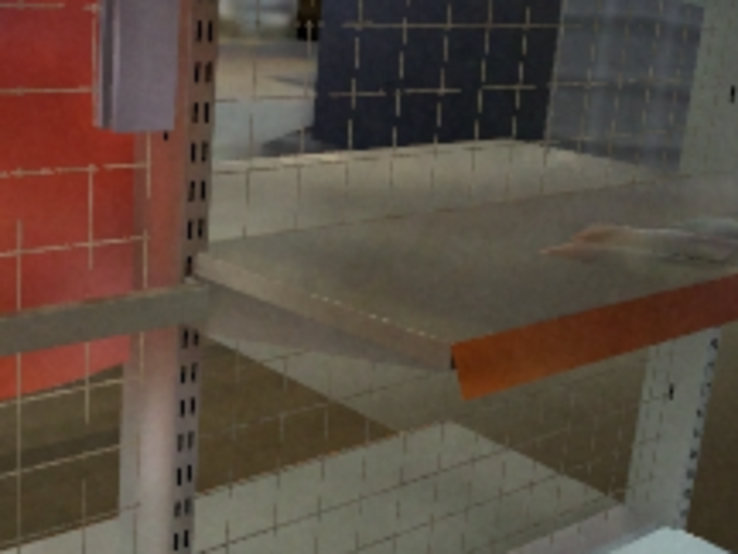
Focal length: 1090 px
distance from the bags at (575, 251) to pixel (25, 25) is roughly 507 millimeters
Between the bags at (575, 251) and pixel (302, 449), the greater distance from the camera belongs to pixel (302, 449).
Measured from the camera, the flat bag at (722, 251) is 1003 millimeters away.
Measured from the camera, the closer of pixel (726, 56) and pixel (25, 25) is pixel (25, 25).
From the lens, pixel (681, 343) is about 1602 millimeters away.
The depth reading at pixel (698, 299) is 914 millimeters.
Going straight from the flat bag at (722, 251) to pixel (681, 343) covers 623 millimeters.
